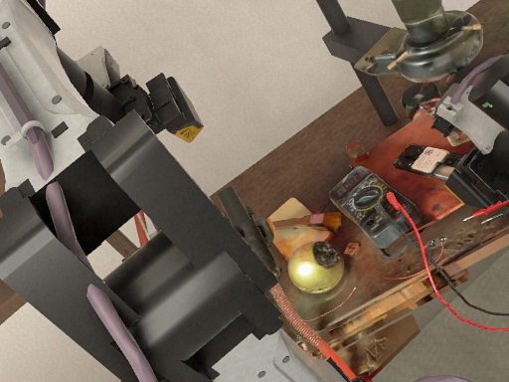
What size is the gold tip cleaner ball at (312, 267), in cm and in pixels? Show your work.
Real size ≈ 7.2 cm
Edges: (288, 267), (343, 267)
Apparent size = 343 - 288 = 55 px
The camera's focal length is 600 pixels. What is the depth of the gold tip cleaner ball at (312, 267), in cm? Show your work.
Depth = focal length · real size / apparent size = 600 · 7.2 / 55 = 78.5 cm
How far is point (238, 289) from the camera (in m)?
0.300
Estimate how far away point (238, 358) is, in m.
0.339
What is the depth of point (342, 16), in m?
0.835
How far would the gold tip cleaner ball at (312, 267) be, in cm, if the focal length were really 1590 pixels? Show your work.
Depth = focal length · real size / apparent size = 1590 · 7.2 / 55 = 208.1 cm
